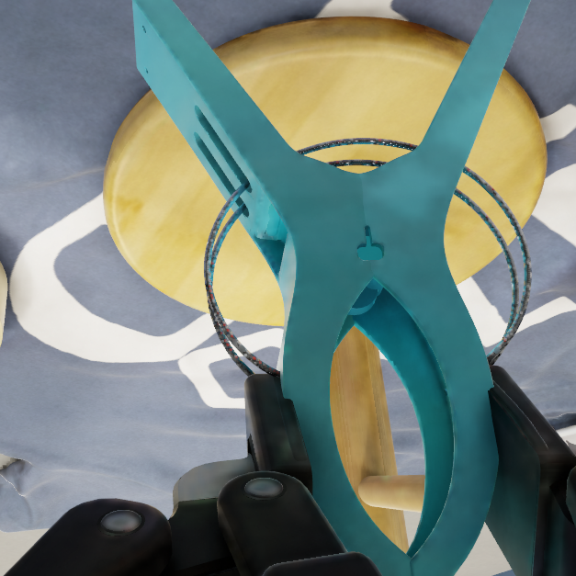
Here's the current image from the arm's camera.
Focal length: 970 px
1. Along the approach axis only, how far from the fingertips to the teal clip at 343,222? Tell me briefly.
Close to 0.008 m.
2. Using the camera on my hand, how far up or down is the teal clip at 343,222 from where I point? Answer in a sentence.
The teal clip at 343,222 is 0.034 m up.
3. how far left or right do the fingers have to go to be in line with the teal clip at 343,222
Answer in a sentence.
That's 0.005 m left.
